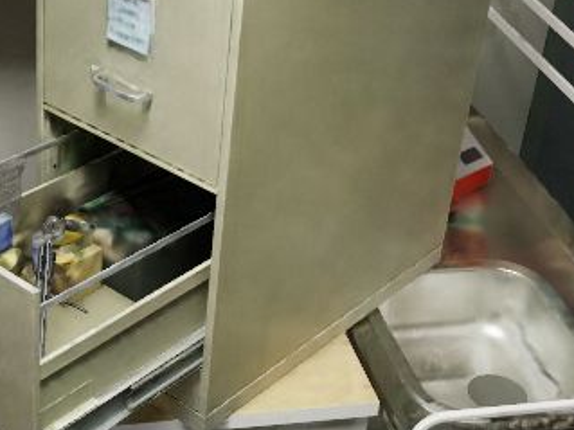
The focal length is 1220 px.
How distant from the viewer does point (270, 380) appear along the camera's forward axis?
201.5 cm

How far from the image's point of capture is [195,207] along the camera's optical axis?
1.98 meters

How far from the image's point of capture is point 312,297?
2.02 meters

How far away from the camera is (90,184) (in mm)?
1992

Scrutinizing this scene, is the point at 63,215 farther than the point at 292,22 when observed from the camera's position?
Yes

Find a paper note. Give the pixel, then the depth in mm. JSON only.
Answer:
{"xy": [121, 27], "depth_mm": 1673}

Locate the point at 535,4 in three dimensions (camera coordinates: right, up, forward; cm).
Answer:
(51.9, 44.2, 258.5)

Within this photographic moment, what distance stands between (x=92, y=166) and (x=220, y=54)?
0.47 metres

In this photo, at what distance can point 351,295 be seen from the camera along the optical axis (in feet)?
7.02

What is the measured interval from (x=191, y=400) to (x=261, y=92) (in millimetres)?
523

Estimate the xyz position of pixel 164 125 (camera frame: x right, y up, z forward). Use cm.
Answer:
(-17.1, 12.6, 169.9)

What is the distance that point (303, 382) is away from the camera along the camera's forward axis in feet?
6.71

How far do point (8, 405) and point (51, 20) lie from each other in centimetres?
56.8

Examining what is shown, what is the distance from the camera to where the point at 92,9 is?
1.70 meters

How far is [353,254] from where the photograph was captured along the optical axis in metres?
2.08

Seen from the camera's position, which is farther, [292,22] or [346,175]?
[346,175]

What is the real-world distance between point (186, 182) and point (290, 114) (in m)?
0.37
